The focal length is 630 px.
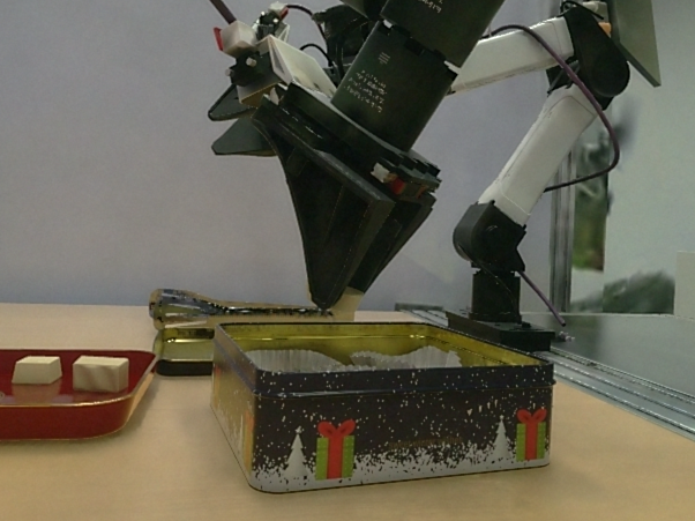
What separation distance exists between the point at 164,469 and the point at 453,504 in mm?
143

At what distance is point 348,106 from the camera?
0.353 m

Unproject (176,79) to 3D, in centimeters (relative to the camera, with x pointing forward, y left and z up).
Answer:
(103.4, 28.2, 29.9)

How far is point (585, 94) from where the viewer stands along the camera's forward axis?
2.541 feet

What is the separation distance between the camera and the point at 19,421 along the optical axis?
34.5 cm

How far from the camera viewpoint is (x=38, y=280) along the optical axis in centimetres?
100.8

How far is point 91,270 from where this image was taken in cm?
102.2

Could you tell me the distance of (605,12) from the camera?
1.211 metres

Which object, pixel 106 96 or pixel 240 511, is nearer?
pixel 240 511

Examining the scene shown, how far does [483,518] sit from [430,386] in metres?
0.067

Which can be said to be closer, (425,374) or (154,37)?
(425,374)

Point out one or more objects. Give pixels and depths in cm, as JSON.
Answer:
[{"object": "white chocolate block", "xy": [104, 377], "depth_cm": 44.7}, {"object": "tin box", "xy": [296, 454], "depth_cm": 29.6}, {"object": "white chocolate cube", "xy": [47, 365], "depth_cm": 46.4}]

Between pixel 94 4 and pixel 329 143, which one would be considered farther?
pixel 94 4

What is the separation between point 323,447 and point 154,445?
0.364ft

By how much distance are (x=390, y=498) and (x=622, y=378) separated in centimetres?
40.2

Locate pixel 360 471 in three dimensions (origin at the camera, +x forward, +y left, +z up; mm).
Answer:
(307, -7, -102)

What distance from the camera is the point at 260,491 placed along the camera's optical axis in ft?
0.969

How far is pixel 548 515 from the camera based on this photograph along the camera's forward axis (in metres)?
0.282
